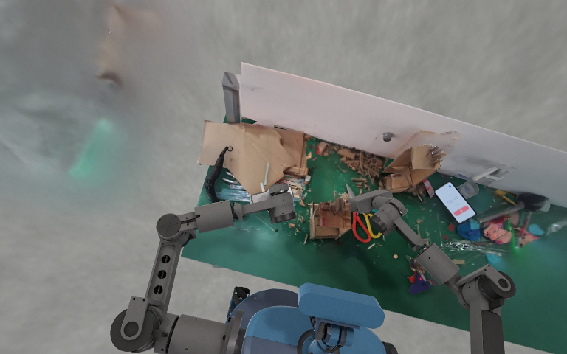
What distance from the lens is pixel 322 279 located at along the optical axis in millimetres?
1211

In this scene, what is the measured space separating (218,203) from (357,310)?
44.7cm

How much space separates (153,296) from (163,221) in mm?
186

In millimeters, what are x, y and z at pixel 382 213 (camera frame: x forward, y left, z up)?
(987, -294, -109)

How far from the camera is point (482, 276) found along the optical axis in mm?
827

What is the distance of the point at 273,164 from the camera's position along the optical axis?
135.1 centimetres

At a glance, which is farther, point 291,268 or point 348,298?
point 291,268

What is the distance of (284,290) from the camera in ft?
5.190

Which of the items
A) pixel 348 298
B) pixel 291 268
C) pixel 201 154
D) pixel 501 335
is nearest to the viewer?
pixel 348 298

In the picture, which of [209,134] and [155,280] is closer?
[155,280]

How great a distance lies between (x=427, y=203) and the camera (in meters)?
1.361

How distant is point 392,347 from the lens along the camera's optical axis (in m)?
0.757

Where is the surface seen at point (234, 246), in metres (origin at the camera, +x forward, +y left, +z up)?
(1.223, 0.181, -0.258)

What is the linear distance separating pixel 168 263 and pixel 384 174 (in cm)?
92.6

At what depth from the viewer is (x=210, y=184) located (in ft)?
4.150

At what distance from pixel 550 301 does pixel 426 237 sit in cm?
51.5

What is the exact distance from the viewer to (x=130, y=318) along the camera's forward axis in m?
0.686
